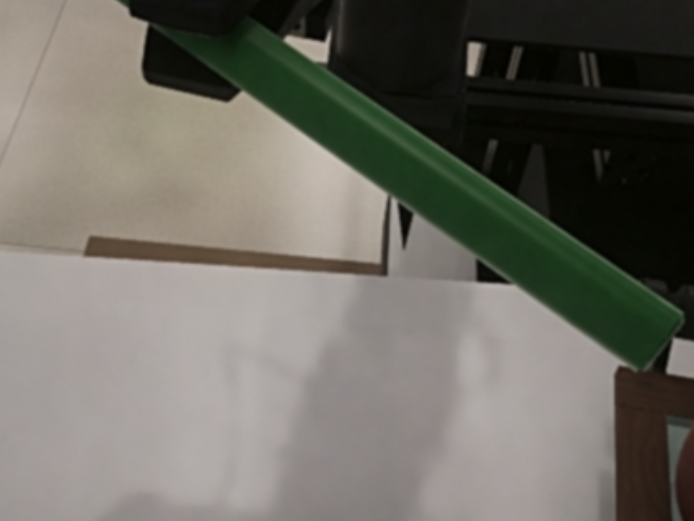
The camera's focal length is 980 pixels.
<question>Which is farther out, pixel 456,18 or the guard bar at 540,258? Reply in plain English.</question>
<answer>In terms of distance to the camera, between pixel 456,18 and the guard bar at 540,258 the larger belongs to pixel 456,18.</answer>
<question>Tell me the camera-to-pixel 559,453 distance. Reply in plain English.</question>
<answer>Pixel 559,453 lies at roughly 19 inches from the camera.</answer>
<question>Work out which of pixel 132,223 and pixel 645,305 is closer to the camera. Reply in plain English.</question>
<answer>From the camera's viewpoint, the closer of pixel 132,223 and pixel 645,305 is pixel 645,305.</answer>
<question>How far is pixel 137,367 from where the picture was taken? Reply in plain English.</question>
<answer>From where the picture was taken, pixel 137,367 is about 19 inches away.</answer>
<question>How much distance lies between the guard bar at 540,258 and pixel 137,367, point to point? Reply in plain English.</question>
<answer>The distance separating the guard bar at 540,258 and pixel 137,367 is roughly 14 inches.</answer>
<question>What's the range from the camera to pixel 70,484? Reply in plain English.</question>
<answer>Pixel 70,484 sits 18 inches from the camera.</answer>
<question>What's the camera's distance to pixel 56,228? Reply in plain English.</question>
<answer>Pixel 56,228 lies at roughly 58 inches from the camera.</answer>
